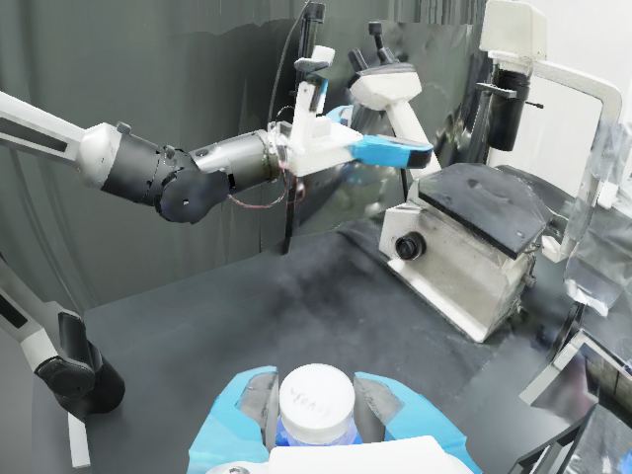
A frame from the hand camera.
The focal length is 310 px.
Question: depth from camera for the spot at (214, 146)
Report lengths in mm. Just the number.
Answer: 279

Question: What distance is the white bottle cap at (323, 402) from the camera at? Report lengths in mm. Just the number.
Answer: 137

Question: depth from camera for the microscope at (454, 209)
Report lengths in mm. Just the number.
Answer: 360

